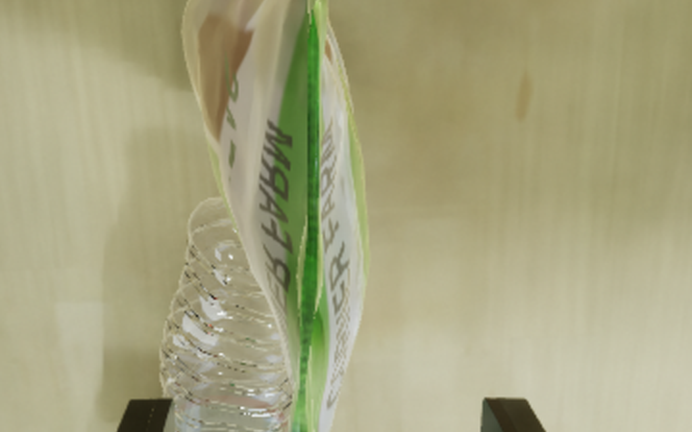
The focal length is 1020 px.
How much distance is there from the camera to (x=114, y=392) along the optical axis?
0.433 m

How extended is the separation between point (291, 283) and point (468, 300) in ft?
0.705

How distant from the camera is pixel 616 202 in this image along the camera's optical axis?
15.97 inches

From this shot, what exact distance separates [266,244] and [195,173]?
17.1cm

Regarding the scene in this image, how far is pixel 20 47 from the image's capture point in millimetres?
363

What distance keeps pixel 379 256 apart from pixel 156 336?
9.8 centimetres

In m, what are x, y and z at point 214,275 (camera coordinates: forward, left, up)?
(0.354, 0.046, -0.020)

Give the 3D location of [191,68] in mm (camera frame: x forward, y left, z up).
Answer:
(300, 46, 44)

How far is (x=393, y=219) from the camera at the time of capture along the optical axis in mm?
404

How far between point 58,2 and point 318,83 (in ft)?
0.777

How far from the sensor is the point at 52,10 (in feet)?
1.173

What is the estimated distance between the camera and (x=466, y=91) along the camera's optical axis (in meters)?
0.381

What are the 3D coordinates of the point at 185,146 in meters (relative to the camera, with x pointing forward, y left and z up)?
(0.384, 0.061, 0.026)

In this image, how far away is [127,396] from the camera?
1.425 ft

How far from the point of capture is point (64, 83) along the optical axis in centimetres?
37.0

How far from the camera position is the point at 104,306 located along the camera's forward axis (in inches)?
16.30

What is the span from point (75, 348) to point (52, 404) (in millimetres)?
30

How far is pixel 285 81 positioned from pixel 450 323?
0.246 m
